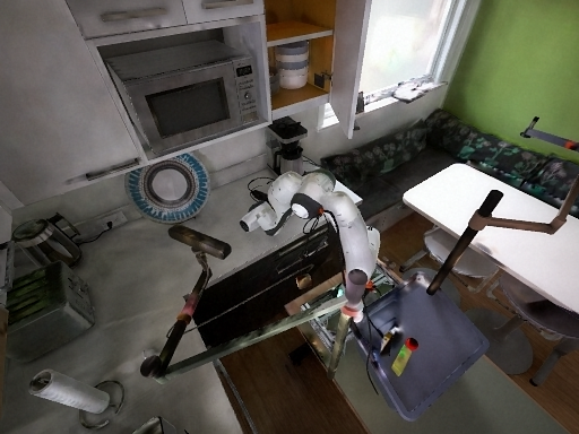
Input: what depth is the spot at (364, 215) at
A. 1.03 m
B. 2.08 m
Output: B
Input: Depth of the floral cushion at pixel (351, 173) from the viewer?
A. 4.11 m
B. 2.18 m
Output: B
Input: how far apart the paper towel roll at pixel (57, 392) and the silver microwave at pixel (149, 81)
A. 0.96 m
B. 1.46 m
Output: A
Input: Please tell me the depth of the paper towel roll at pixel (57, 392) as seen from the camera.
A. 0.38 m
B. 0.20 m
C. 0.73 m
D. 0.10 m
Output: C
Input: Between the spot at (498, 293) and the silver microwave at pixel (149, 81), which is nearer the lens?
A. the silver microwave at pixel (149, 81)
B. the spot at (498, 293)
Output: A
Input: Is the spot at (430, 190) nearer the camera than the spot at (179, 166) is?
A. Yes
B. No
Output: B
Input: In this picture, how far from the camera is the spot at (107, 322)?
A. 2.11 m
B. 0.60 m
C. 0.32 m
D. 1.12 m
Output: D
